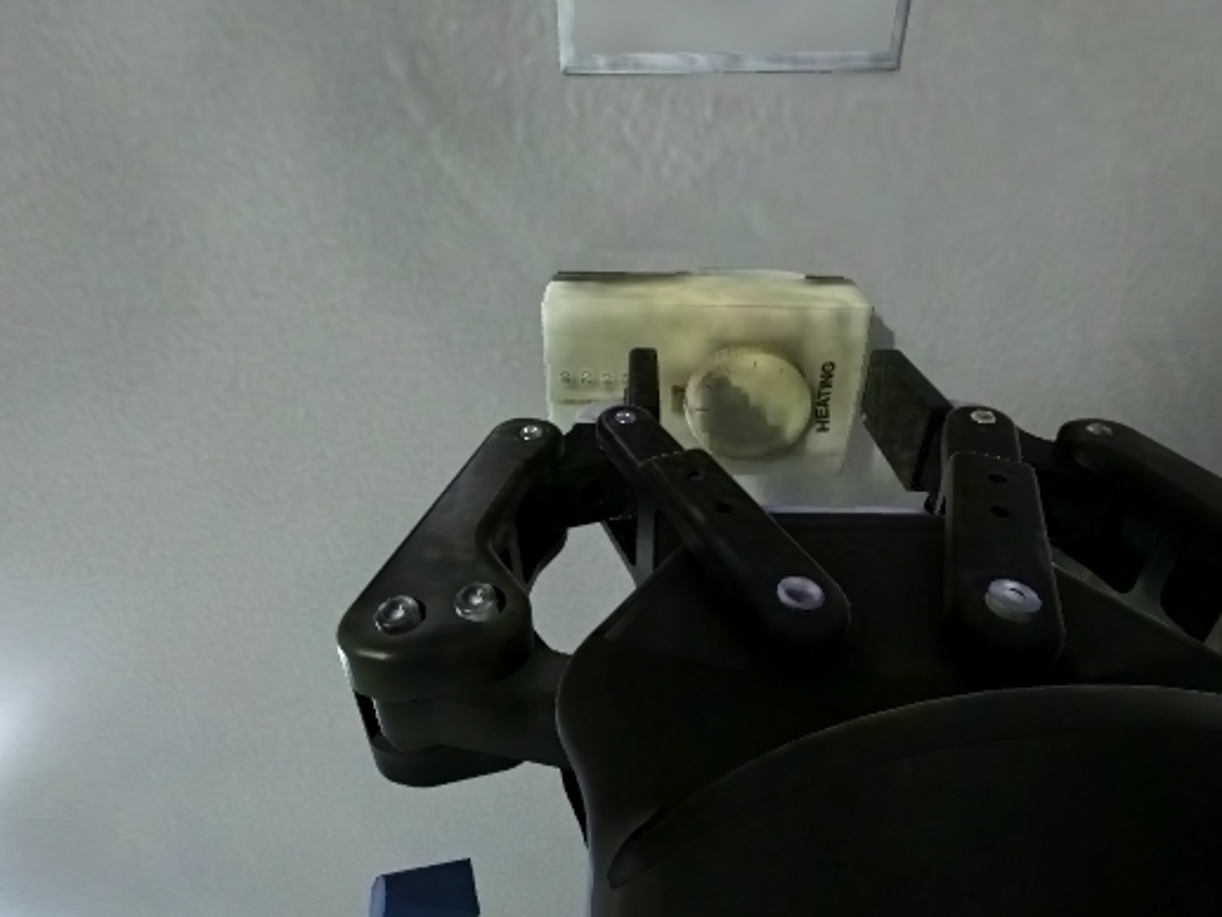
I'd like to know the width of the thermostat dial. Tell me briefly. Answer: Somewhere near 4.3 centimeters.
